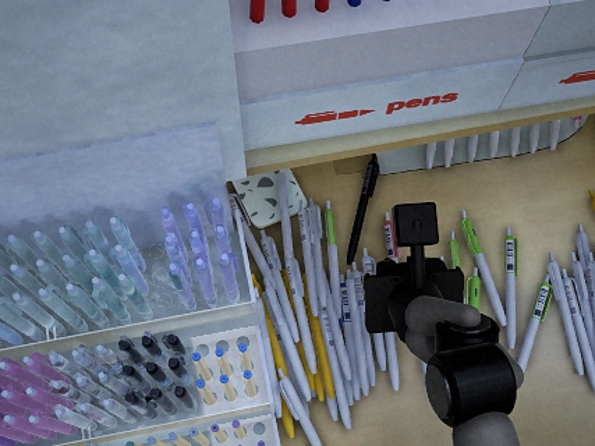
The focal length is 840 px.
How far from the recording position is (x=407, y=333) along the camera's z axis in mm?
823

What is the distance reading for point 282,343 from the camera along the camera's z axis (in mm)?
950

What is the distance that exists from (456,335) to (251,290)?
190 millimetres

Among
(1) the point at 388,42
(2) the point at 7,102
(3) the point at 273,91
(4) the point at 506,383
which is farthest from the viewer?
(4) the point at 506,383

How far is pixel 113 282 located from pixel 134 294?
4.5cm

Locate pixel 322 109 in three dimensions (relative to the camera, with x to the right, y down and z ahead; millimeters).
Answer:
(19, -87, 642)

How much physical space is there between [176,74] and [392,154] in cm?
56.0

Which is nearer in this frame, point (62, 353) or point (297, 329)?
point (62, 353)

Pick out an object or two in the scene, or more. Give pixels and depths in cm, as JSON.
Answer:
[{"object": "white pen", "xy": [333, 324], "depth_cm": 94.6}, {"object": "black pen", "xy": [159, 377], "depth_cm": 73.5}, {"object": "purple ballpoint", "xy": [222, 240], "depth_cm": 65.6}]

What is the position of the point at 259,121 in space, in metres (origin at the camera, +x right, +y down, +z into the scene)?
(-0.029, -0.077, 0.643)

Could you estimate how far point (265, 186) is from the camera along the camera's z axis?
1.01 m

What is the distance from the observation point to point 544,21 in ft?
1.91

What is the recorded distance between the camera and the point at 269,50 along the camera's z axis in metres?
0.55

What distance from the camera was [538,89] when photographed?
0.68 m

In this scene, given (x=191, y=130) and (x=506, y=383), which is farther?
(x=506, y=383)

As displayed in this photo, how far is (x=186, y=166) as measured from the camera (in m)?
0.63

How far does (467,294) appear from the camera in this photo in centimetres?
97.5

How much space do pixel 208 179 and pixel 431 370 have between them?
253mm
